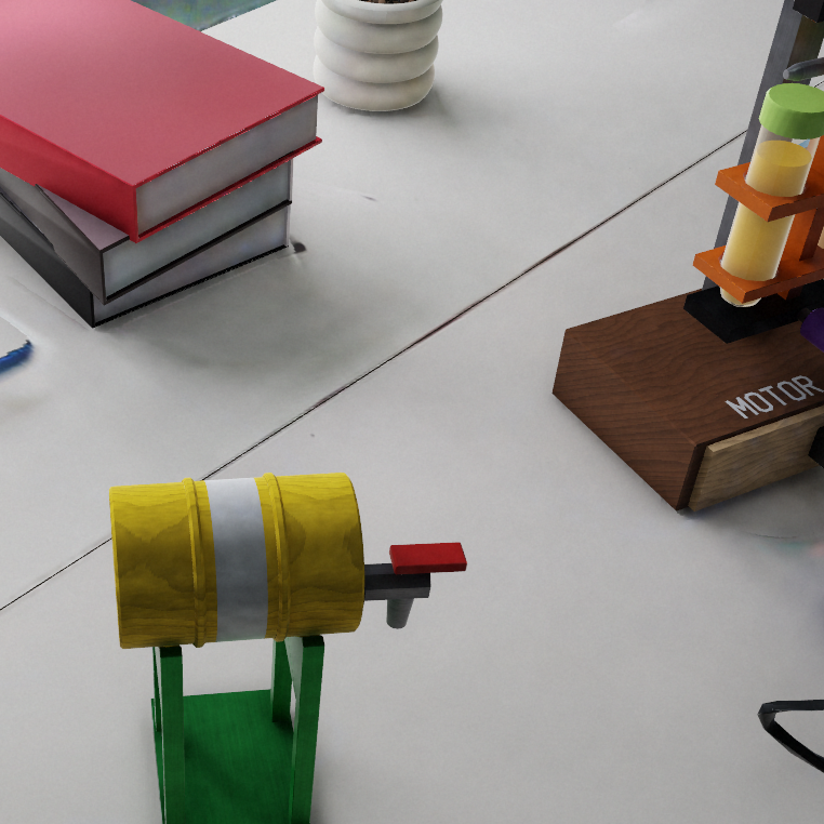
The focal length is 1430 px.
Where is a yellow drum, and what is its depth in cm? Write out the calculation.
Pixel: (264, 566)
Edge pixels: (113, 568), (363, 550)
Size in pixels = sqrt((363 - 113)^2 + (568 - 550)^2) = 251 px
Actual size ≈ 8.8 cm
Distance = focal length * actual size / size in pixels = 1430 * 8.8 / 251 = 50.1 cm
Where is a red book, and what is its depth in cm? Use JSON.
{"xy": [7, 48], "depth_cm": 91.2}
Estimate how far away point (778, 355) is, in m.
0.800
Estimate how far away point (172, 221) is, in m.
0.843
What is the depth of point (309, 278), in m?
0.922
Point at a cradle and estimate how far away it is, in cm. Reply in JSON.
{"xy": [211, 810], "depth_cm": 60.9}
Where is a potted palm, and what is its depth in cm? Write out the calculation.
Pixel: (386, 14)
Edge pixels: (315, 5), (442, 9)
Size in pixels = sqrt((442 - 315)^2 + (9 - 5)^2) = 127 px
Actual size ≈ 9.3 cm
Distance = focal length * actual size / size in pixels = 1430 * 9.3 / 127 = 104.7 cm
